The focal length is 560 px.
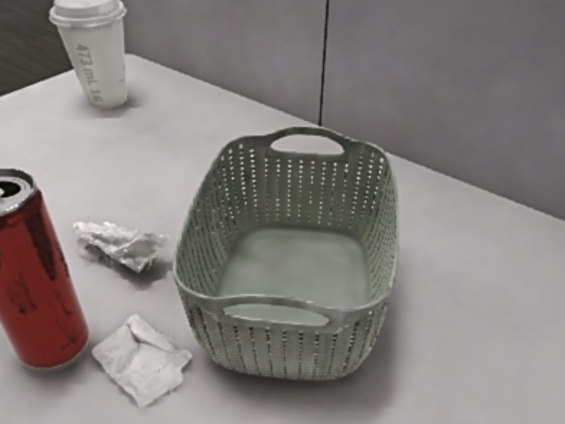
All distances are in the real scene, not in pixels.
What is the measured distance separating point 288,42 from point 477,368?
447 mm

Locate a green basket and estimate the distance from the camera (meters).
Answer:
(286, 303), 0.337 meters

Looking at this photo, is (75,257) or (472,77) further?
(472,77)

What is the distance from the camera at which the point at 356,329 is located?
35.4 centimetres

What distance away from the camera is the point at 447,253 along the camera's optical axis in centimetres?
52.7

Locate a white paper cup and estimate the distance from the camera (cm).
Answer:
(101,72), 73.4 cm

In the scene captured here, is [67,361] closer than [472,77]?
Yes

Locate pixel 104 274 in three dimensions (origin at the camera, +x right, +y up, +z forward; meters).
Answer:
(-0.161, -0.058, 0.504)

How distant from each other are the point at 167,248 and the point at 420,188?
0.905 feet

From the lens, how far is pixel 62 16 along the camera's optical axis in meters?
0.692

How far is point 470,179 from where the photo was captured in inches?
24.34

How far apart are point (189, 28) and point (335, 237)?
0.417m

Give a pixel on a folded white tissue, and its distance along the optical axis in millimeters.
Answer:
(133, 364), 411 millimeters

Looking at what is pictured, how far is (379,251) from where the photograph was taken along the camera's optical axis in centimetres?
48.2

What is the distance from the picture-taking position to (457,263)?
1.693ft

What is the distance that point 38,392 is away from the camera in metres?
0.400

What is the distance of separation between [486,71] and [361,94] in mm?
150

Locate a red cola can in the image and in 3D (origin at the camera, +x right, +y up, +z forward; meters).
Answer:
(54, 323), at (-0.162, -0.080, 0.390)

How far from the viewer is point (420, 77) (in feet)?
1.984

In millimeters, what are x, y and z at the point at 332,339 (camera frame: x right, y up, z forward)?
(32, -83, 358)
